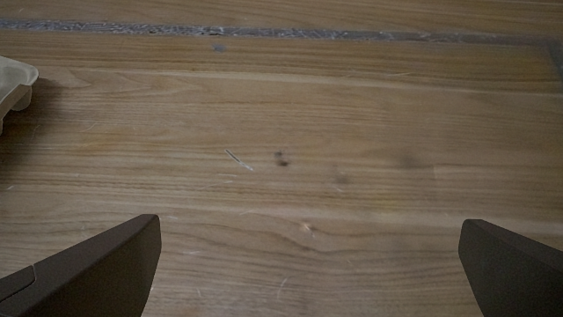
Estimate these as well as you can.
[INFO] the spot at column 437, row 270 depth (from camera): 37.3 centimeters
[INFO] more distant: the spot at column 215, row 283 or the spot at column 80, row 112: the spot at column 80, row 112
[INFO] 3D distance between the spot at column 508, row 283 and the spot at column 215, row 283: 30.8 centimeters
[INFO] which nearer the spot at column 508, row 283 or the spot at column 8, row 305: the spot at column 8, row 305
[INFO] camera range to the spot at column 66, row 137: 45.6 centimeters
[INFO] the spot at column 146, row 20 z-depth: 56.6 centimeters
